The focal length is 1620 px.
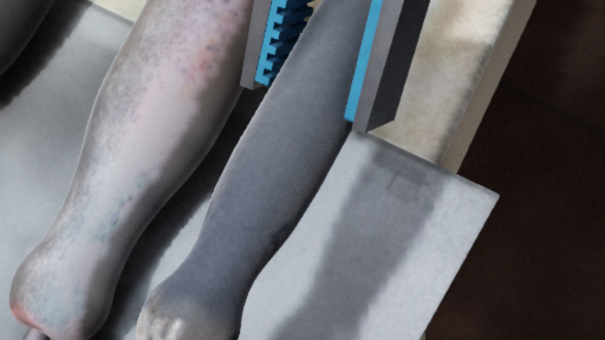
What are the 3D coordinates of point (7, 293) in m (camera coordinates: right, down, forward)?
(-0.083, 0.035, 0.452)

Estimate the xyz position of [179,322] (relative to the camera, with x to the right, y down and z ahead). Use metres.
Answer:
(-0.028, 0.035, 0.365)

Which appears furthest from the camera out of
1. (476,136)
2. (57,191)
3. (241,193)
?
(476,136)

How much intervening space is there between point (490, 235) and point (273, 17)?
0.812m

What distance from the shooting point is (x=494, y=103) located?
123.1 cm

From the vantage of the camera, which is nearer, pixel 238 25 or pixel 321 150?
pixel 321 150

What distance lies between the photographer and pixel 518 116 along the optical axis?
122.5 centimetres

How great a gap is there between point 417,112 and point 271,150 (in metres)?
0.099

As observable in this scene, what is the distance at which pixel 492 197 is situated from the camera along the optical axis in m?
0.456

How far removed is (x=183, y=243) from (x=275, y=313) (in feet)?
0.111

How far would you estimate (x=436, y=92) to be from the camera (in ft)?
1.551

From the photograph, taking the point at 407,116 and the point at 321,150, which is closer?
the point at 321,150

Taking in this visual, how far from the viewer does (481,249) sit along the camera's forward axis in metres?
1.182

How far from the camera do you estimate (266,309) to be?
1.463 feet

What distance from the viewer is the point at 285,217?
1.247 feet

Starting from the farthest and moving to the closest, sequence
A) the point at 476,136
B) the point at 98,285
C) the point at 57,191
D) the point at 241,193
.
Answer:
1. the point at 476,136
2. the point at 57,191
3. the point at 98,285
4. the point at 241,193

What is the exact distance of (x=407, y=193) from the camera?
458mm

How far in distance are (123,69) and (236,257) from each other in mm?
89

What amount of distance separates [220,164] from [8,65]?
6.8 centimetres

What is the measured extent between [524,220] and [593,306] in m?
0.082

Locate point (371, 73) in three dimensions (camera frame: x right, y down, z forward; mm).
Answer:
(16, -23, 382)

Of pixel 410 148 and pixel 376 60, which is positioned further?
pixel 410 148

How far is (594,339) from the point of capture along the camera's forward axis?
1150 millimetres
